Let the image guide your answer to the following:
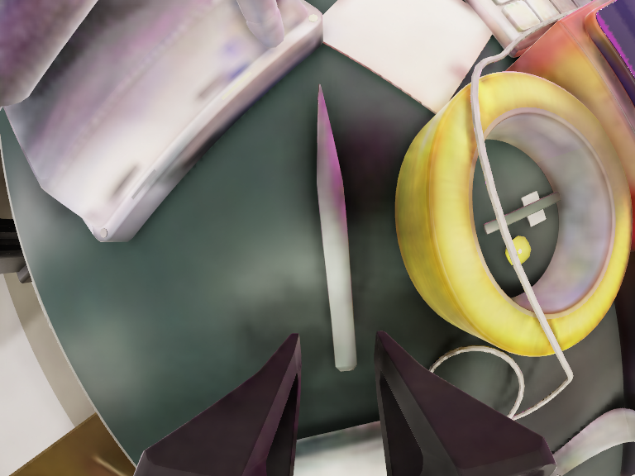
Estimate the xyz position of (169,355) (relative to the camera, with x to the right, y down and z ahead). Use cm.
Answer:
(-7.3, 5.8, 14.2)

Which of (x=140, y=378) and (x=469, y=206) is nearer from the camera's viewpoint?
(x=469, y=206)

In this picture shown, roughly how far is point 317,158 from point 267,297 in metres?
0.06

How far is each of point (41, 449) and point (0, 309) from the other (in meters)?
0.68

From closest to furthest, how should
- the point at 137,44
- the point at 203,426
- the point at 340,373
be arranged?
1. the point at 203,426
2. the point at 137,44
3. the point at 340,373

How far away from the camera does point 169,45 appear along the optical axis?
3.56 inches

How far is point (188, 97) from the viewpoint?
111 mm

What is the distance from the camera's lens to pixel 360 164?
0.14 meters

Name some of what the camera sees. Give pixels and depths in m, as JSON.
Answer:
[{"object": "slim pointed utensil", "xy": [348, 345], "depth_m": 0.137}, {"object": "yellow tape roll", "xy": [583, 159], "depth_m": 0.103}, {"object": "thin cable", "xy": [489, 184], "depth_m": 0.087}]

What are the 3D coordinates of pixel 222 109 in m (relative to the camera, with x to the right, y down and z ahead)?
(-0.039, -0.052, 0.122)

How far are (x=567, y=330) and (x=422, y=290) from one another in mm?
64

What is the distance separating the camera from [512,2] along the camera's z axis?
122 millimetres

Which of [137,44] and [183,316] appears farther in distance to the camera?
[183,316]

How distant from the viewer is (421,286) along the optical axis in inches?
4.94

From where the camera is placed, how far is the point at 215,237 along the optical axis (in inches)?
5.56

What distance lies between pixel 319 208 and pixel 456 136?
63mm

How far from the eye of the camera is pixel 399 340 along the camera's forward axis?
0.455ft

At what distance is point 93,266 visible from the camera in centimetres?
14.4
